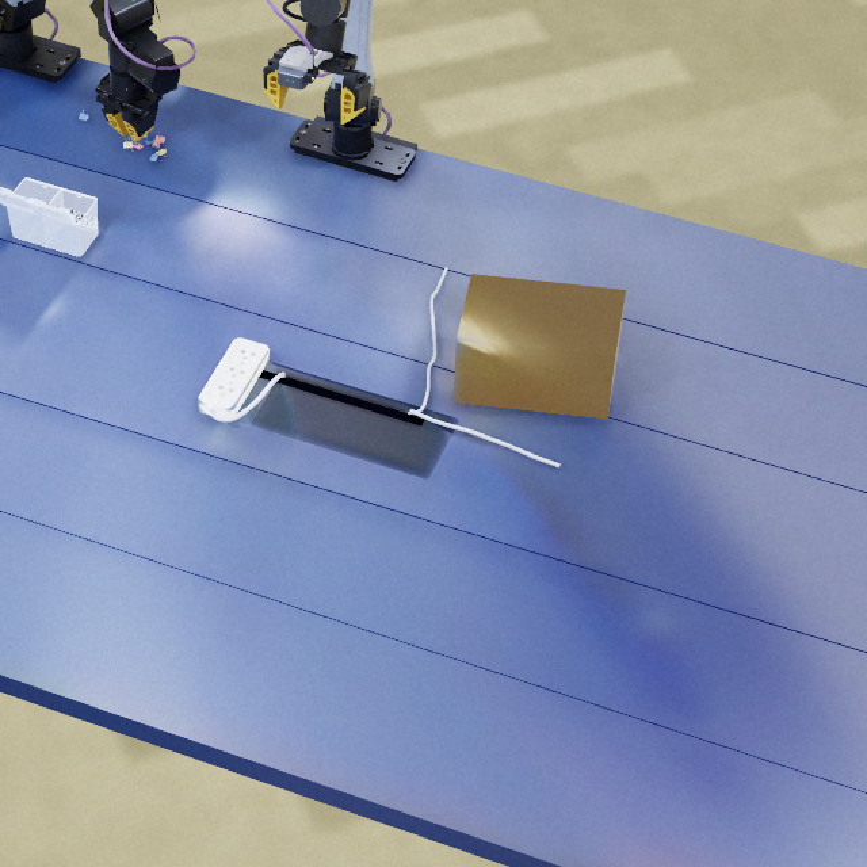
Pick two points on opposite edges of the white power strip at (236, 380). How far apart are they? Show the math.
Physical size: about 6.1 cm
Edge pixels: (216, 368), (251, 389)
Size in the image = sqrt((251 - 216)^2 + (389 - 368)^2) = 41 px
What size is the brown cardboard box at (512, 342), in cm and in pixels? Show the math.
Physical size: about 23.1 cm
Edge pixels: (456, 337), (617, 354)
Size in the image = sqrt((617 - 456)^2 + (354 - 337)^2) = 162 px
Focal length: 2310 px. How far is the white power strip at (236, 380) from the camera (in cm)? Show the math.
Distance = focal length * physical size / size in the image = 2310 * 6.1 / 41 = 343.7 cm
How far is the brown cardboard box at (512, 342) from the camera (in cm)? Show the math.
Distance = focal length * physical size / size in the image = 2310 * 23.1 / 162 = 329.4 cm
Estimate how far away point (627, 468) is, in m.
3.319
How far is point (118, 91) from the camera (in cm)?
364.7
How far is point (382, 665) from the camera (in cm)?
306.0
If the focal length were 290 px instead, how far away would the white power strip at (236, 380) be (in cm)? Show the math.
Distance = focal length * physical size / size in the image = 290 * 6.1 / 41 = 43.1 cm
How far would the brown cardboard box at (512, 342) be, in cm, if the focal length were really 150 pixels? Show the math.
Distance = focal length * physical size / size in the image = 150 * 23.1 / 162 = 21.4 cm
